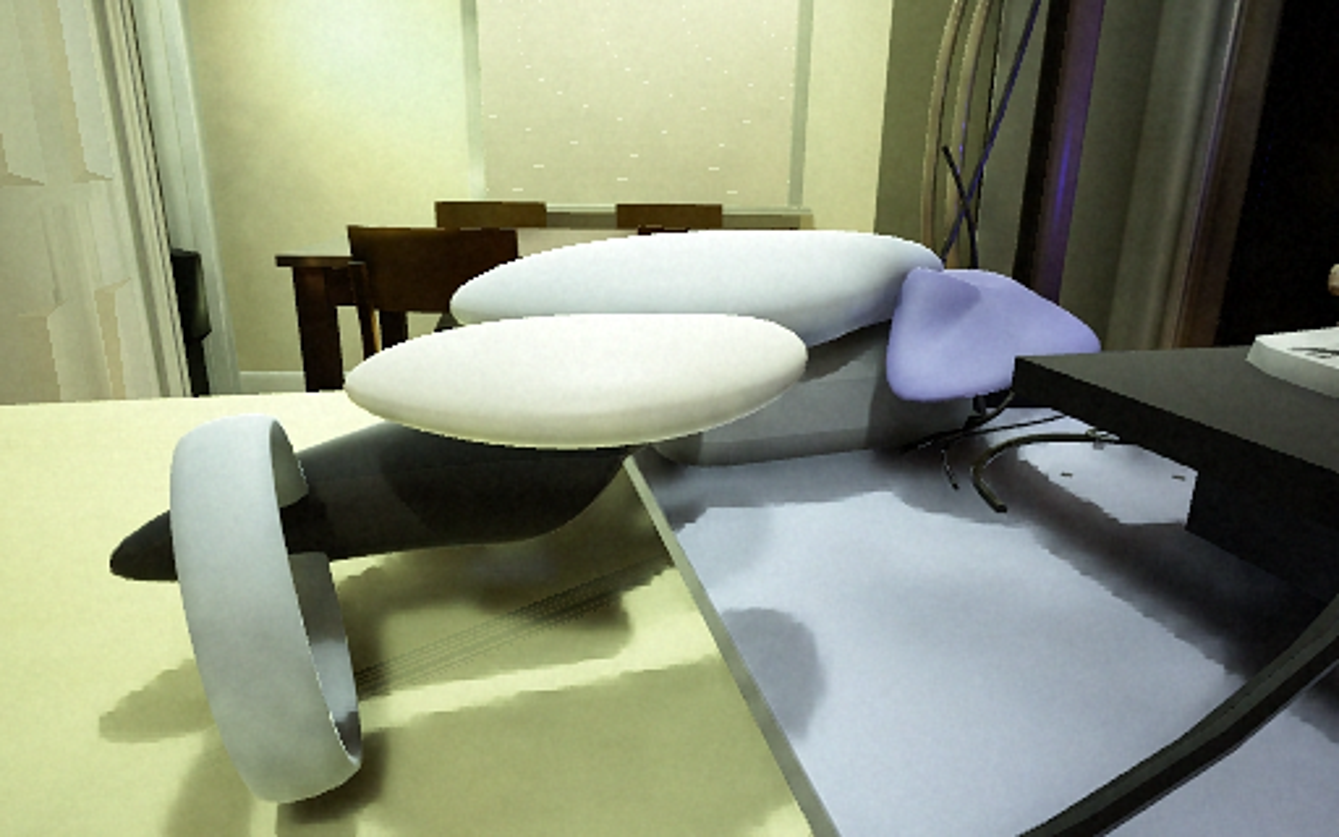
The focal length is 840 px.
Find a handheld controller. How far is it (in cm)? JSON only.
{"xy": [273, 717], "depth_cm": 14.5}
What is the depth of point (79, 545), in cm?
29.6
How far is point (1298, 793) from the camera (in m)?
0.172
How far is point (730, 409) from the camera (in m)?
0.180
